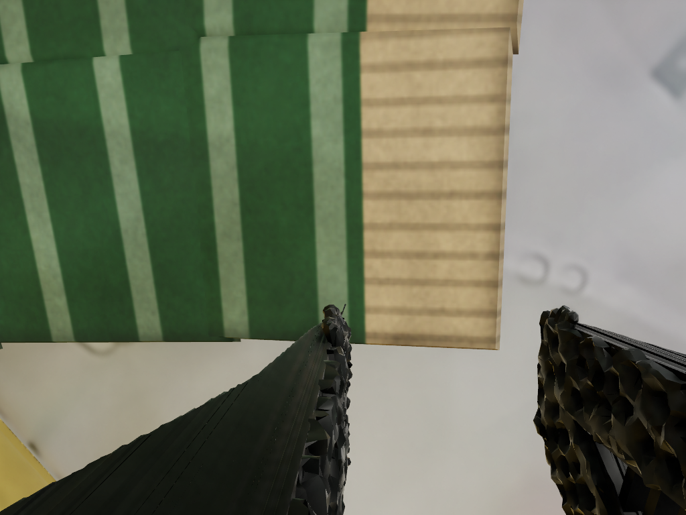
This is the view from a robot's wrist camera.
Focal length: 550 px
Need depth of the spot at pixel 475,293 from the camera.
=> About 129 millimetres from the camera.
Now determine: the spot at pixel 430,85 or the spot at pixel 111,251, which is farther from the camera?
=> The spot at pixel 111,251, by depth.
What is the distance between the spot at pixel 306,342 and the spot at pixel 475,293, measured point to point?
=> The distance is about 70 millimetres.
